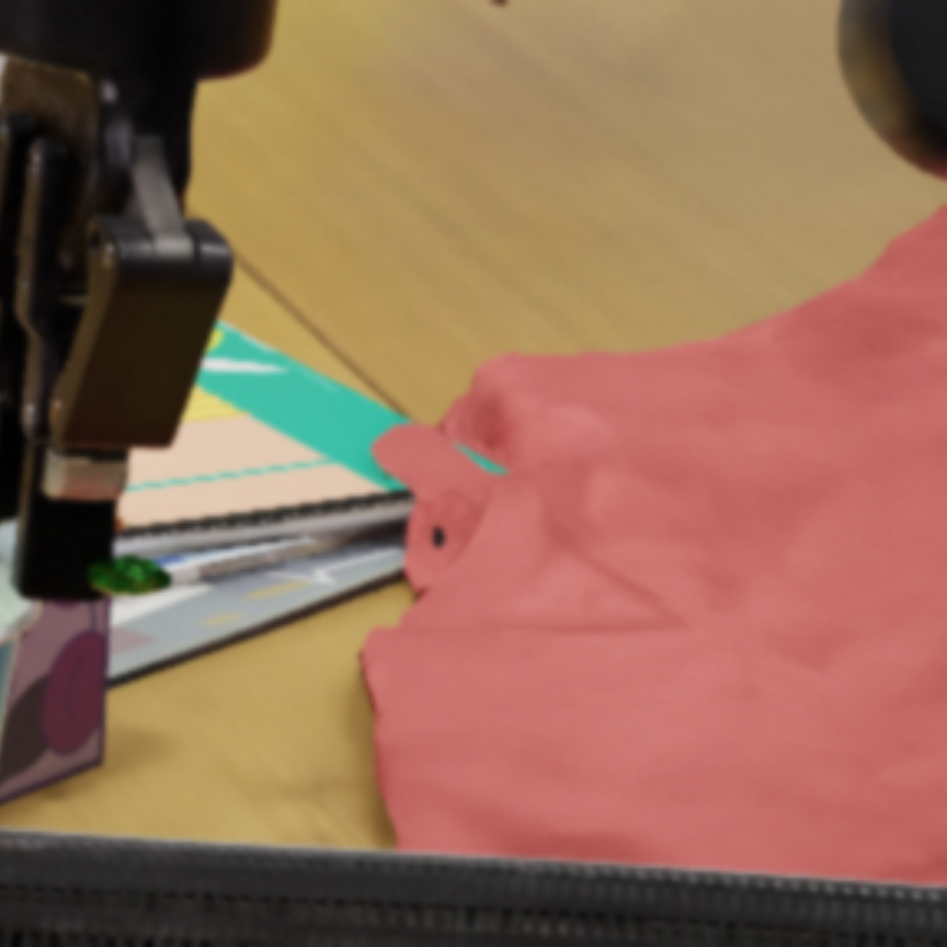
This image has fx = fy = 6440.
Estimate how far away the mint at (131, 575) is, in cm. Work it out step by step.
Real size ≈ 1.8 cm
Edge pixels: (89, 575), (170, 575)
Apparent size = 170 − 89 = 81 px
Depth = focal length × real size ÷ apparent size = 6440 × 1.8 ÷ 81 = 143.1 cm
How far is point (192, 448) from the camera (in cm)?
195.2
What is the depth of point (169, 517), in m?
1.89
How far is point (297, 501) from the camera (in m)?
1.90
